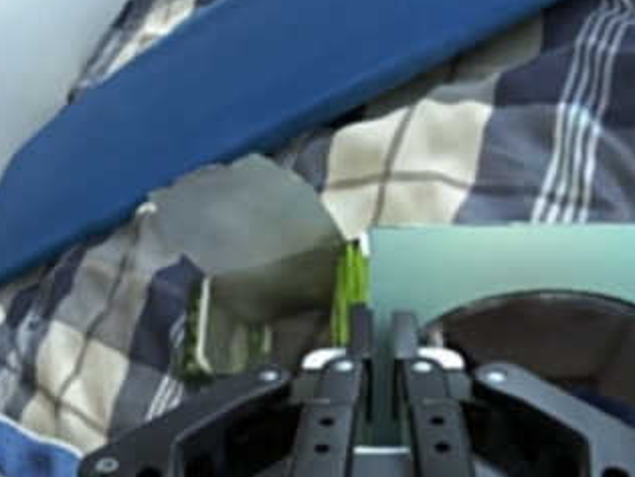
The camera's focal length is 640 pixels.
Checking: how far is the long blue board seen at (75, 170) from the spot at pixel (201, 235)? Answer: 53.3 cm
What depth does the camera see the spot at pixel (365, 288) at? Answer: Depth: 37.0 cm.
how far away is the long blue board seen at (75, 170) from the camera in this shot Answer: It's roughly 84.7 cm from the lens.
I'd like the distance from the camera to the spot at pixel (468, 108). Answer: The camera is 50.4 cm from the spot at pixel (468, 108).
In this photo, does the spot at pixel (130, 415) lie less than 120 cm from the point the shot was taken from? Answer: Yes
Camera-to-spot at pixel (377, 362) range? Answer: About 18.4 cm.
